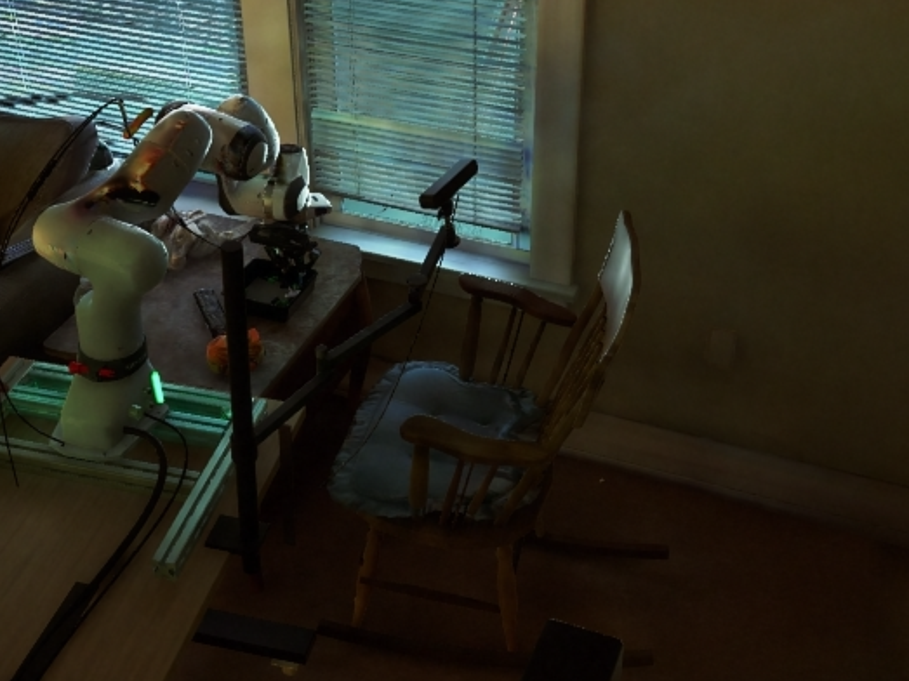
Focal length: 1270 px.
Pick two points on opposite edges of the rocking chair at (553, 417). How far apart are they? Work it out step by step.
True size ~ 104.8 cm
Endpoints: (468, 663), (626, 210)
Apparent size = sqrt((626 - 468)**2 + (663 - 210)**2) = 480 px
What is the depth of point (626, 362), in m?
3.17
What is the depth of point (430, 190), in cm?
235.4
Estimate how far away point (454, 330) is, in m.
3.33
